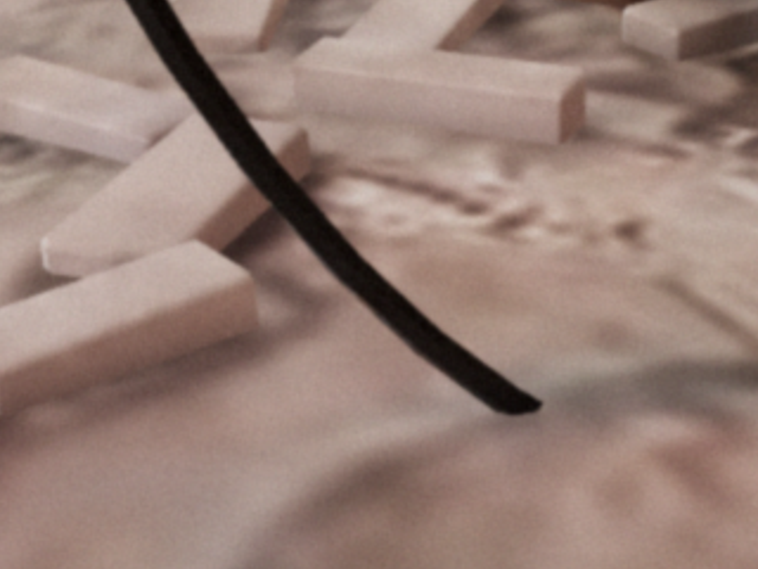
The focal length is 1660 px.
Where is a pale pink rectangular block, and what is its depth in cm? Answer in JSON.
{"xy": [455, 103], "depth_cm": 43.0}
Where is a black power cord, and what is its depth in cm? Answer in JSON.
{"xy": [162, 29], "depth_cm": 23.9}
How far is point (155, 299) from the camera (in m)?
0.316
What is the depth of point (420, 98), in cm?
43.3
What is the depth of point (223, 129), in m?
0.252
